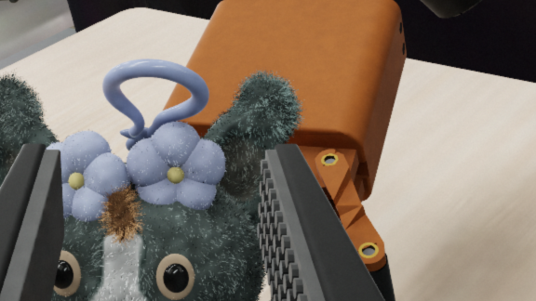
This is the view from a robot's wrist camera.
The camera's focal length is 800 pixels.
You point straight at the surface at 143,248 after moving 0.4 cm to the left and 3.7 cm down.
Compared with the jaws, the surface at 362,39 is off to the right.
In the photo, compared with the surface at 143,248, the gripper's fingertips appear higher.
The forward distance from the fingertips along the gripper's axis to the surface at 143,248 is 3.8 cm.
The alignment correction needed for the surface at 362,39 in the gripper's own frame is 8.1 cm to the right and 1.6 cm down.
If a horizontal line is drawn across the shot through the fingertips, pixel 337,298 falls below it.
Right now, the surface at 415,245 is 36.1 cm from the gripper tips.
